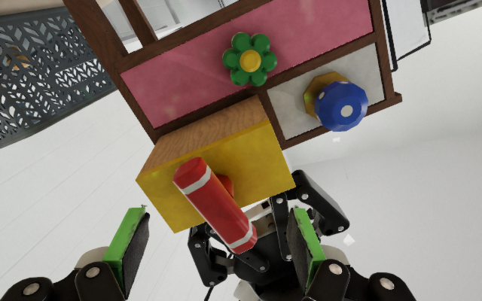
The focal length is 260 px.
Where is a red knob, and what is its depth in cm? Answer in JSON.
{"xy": [209, 189], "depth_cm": 13.9}
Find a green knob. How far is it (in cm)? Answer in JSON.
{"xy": [246, 65], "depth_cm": 18.1}
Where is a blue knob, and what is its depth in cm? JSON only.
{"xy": [337, 116], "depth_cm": 19.6}
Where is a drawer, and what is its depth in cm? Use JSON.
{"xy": [294, 114], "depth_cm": 23.5}
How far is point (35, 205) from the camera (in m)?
1.600
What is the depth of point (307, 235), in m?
0.124
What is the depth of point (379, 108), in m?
0.238
